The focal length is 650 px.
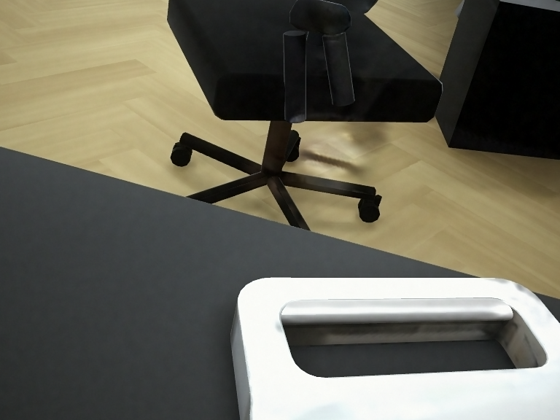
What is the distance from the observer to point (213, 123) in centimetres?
194.0

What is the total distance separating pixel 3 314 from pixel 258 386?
0.321 ft

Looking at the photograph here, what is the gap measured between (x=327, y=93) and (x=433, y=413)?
1.039 m

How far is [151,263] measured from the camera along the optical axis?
0.871 ft

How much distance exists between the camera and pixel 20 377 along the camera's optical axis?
20.9cm

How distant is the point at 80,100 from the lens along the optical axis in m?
1.900

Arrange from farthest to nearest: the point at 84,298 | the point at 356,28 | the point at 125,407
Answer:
the point at 356,28, the point at 84,298, the point at 125,407

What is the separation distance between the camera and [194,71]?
1277 millimetres

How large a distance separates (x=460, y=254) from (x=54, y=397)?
151.2 cm

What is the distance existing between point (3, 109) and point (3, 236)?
5.500 ft

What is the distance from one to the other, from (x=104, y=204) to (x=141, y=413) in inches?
4.53

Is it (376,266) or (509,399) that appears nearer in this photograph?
(509,399)

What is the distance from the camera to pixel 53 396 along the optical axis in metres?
0.205

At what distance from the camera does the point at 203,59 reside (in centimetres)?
121.4

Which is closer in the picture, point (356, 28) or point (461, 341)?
point (461, 341)

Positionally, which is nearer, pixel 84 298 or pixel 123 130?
pixel 84 298

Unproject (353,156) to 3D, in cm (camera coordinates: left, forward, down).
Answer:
(-22.0, 193.7, -16.1)

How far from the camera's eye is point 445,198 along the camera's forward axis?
1.835 metres

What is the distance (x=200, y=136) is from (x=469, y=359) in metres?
1.656

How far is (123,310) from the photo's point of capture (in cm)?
24.1

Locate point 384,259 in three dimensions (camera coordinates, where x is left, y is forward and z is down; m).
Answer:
(-0.048, 0.298, 0.023)

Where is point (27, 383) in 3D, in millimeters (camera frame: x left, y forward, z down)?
(81, 207, 56)

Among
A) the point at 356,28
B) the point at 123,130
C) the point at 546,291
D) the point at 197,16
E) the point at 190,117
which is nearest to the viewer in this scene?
the point at 197,16
